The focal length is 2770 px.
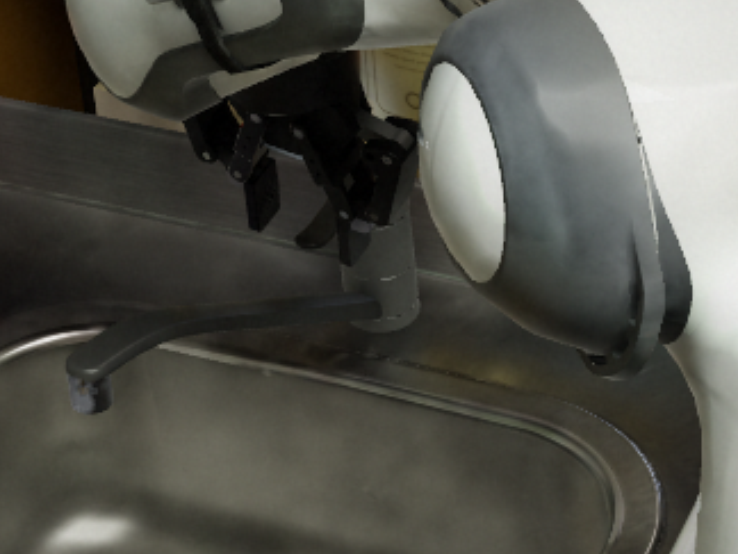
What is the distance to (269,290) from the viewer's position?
169.5 centimetres

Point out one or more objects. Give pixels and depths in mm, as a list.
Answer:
- faucet (87, 400): 1429 mm

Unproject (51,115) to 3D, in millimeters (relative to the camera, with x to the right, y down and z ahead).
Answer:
(-201, -102, 1752)

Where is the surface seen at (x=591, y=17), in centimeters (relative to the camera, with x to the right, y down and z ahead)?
(6.5, -7.6, 81.4)

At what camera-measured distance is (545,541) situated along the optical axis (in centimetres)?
160.9

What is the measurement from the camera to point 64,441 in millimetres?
1708

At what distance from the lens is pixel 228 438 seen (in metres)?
1.68

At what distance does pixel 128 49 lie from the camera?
116.1cm

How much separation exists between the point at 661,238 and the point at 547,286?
37 millimetres

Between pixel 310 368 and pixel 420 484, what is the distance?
94 millimetres

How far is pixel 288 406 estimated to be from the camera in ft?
5.40

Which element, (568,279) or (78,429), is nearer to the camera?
(568,279)

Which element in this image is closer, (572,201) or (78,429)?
(572,201)

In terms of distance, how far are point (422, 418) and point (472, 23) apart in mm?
795

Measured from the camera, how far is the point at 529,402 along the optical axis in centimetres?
158.8

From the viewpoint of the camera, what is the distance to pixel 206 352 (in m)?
1.65

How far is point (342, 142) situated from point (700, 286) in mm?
601
